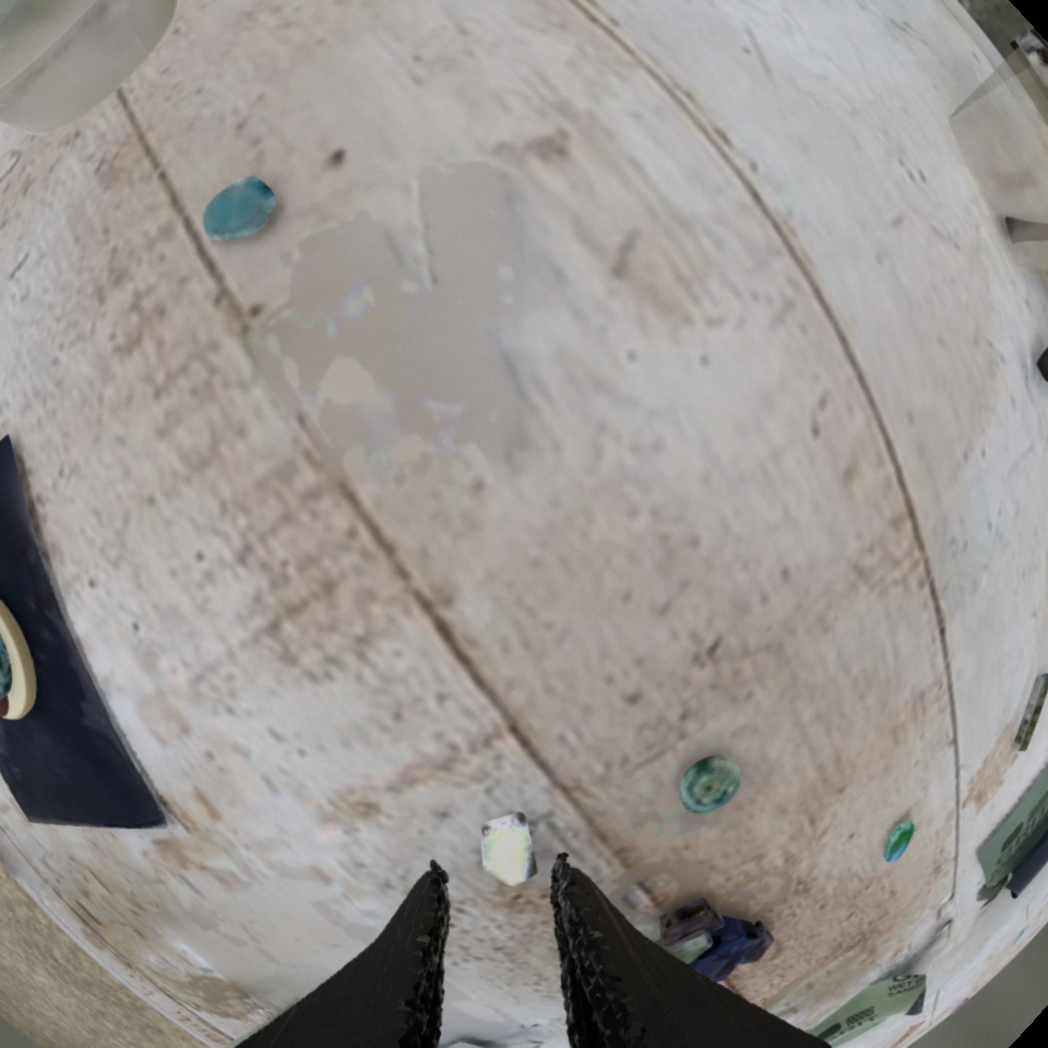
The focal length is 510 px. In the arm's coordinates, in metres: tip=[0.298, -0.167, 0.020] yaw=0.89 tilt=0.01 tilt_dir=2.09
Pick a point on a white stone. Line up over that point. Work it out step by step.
White stone: at (498, 838)
Where the gripper would land: (500, 862)
Gap right in the picture ≈ -0.001 m
Gap up in the picture ≈ 0.008 m
Picture right, in the arm's axes = (cos(yaw), sin(yaw)) = (cos(0.89), sin(0.89)) = (0.629, 0.777)
Picture up, in the arm's axes = (-sin(yaw), cos(yaw)) = (-0.777, 0.629)
Move = gap right · picture right + gap up · picture up = -0.001 · (0.629, 0.777) + 0.008 · (-0.777, 0.629) = (-0.007, 0.004) m
Target = tip + move = (0.298, -0.167) + (-0.007, 0.004) = (0.291, -0.163) m
Length of the move = √((-0.007)² + 0.004²) = 0.008 m
Lined up before moving (within 0.02 m)? 0.008 < 0.02, so yes
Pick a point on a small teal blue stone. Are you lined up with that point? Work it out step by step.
Small teal blue stone: at (243, 202)
Where the gripper would land: (500, 862)
Gap right in the picture ≈ -0.053 m
Gap up in the picture ≈ 0.149 m
Picture right, in the arm's axes = (cos(yaw), sin(yaw)) = (cos(0.89), sin(0.89)) = (0.629, 0.777)
Picture up, in the arm's axes = (-sin(yaw), cos(yaw)) = (-0.777, 0.629)
Move = gap right · picture right + gap up · picture up = -0.053 · (0.629, 0.777) + 0.149 · (-0.777, 0.629) = (-0.149, 0.053) m
Target = tip + move = (0.298, -0.167) + (-0.149, 0.053) = (0.149, -0.114) m
Length of the move = √((-0.149)² + 0.053²) = 0.158 m
Lined up (within 0.02 m)? 0.158 ≥ 0.02, so no
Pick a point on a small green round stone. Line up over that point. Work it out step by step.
Small green round stone: at (707, 785)
Where the gripper would land: (500, 862)
Gap right in the picture ≈ 0.048 m
Gap up in the picture ≈ 0.018 m
Picture right, in the arm's axes = (cos(yaw), sin(yaw)) = (cos(0.89), sin(0.89)) = (0.629, 0.777)
Picture up, in the arm's axes = (-sin(yaw), cos(yaw)) = (-0.777, 0.629)
Move = gap right · picture right + gap up · picture up = 0.048 · (0.629, 0.777) + 0.018 · (-0.777, 0.629) = (0.016, 0.049) m
Target = tip + move = (0.298, -0.167) + (0.016, 0.049) = (0.314, -0.118) m
Length of the move = √(0.016² + 0.049²) = 0.052 m
Lined up before moving (within 0.02 m)? 0.052 ≥ 0.02, so no
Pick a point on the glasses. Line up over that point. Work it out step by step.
Glasses: at (1038, 362)
Where the gripper would land: (500, 862)
Gap right in the picture ≈ 0.172 m
Gap up in the picture ≈ 0.132 m
Picture right, in the arm's axes = (cos(yaw), sin(yaw)) = (cos(0.89), sin(0.89)) = (0.629, 0.777)
Picture up, in the arm's axes = (-sin(yaw), cos(yaw)) = (-0.777, 0.629)
Move = gap right · picture right + gap up · picture up = 0.172 · (0.629, 0.777) + 0.132 · (-0.777, 0.629) = (0.006, 0.217) m
Target = tip + move = (0.298, -0.167) + (0.006, 0.217) = (0.304, 0.050) m
Length of the move = √(0.006² + 0.217²) = 0.217 m
Lined up before moving (within 0.02 m)? 0.217 ≥ 0.02, so no
